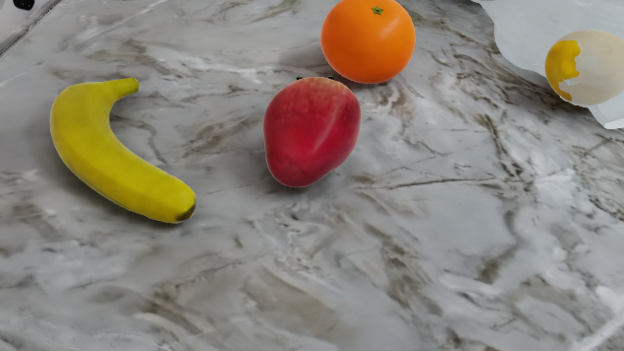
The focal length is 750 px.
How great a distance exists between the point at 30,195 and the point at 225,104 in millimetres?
159

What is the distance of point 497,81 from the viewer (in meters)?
0.59

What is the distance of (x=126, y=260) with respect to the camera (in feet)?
1.26

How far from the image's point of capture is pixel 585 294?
39.0cm

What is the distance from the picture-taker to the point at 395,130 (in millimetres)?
515

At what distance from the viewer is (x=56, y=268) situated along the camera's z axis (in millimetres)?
377

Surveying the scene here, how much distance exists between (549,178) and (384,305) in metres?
0.17

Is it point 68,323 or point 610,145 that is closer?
point 68,323

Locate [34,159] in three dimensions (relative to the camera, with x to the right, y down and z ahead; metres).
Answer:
(-0.173, -0.010, 0.457)

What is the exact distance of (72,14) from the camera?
64.5 centimetres

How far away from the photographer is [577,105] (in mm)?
561

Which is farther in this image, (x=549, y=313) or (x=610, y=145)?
(x=610, y=145)

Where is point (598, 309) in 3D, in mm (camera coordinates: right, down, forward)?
(143, 67, 382)

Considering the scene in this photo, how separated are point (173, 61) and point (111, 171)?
7.45 inches

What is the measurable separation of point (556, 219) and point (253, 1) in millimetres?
370

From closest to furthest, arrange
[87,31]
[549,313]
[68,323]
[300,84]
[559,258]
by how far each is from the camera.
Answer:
[68,323]
[549,313]
[559,258]
[300,84]
[87,31]

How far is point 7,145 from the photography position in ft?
1.53
